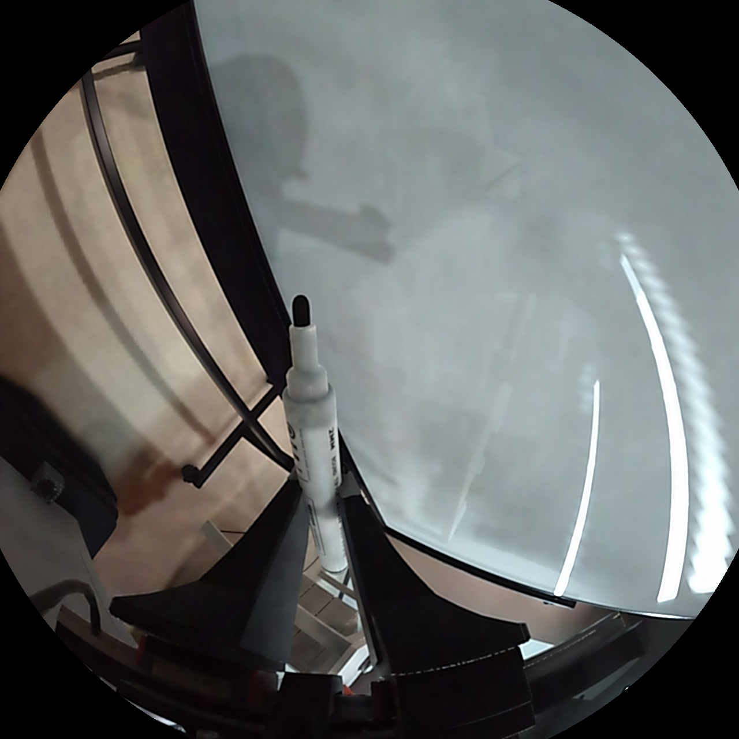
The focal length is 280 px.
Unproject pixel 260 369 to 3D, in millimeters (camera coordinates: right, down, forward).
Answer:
(-400, -1, 989)

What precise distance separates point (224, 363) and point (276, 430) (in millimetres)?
403

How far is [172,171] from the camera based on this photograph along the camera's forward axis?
500 millimetres

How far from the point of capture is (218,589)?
0.145ft

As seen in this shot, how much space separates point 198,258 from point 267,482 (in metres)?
0.952

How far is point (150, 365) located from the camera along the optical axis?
628 mm

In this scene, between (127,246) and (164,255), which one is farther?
(164,255)

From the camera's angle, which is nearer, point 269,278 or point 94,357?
point 269,278

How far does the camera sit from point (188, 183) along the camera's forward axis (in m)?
0.111

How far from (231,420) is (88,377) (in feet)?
1.738

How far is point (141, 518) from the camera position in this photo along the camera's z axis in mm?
633

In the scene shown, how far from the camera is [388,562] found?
2.34 inches

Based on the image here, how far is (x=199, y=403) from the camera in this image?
0.796 metres

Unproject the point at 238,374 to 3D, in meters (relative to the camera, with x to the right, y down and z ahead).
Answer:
(-0.454, 0.019, 0.910)

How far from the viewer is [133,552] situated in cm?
59.5

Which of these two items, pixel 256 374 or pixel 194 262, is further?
pixel 256 374

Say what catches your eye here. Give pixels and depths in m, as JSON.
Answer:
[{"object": "whiteboard pen", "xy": [316, 477], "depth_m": 0.082}]

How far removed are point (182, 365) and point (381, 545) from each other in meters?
0.865
